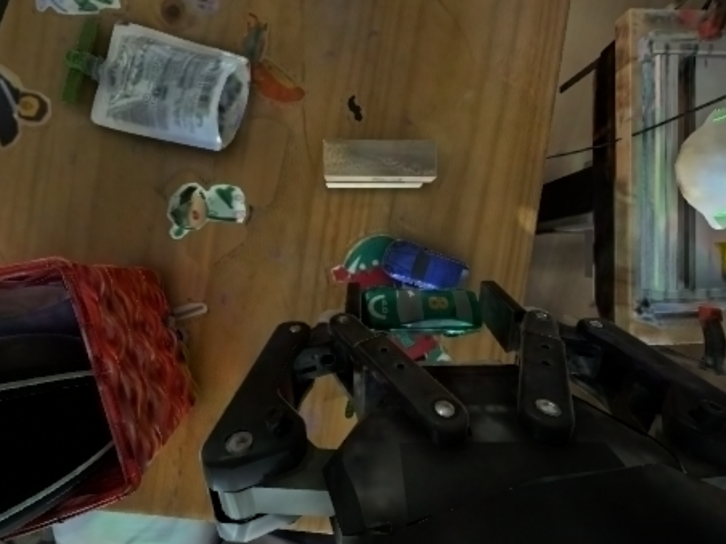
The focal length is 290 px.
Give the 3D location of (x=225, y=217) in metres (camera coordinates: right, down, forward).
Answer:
(-0.110, -0.045, 0.237)

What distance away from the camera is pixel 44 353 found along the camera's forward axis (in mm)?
154

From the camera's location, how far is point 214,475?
0.067m

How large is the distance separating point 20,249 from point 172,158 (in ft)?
0.451

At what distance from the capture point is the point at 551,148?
1.167 meters

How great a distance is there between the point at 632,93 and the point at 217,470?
74.4cm

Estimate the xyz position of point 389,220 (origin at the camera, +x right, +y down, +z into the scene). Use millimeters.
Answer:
(22, -43, 240)

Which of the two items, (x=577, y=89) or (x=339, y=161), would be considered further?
(x=577, y=89)

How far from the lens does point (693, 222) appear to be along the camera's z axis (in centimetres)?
47.3

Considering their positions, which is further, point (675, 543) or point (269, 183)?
point (269, 183)

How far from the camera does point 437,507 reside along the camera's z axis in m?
0.059

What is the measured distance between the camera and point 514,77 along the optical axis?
23.5 centimetres

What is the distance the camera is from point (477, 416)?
0.078 m

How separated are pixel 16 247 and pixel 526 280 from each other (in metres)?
0.409

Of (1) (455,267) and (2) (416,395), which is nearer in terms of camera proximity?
(2) (416,395)

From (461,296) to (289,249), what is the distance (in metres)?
0.141

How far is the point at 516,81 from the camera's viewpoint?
235mm
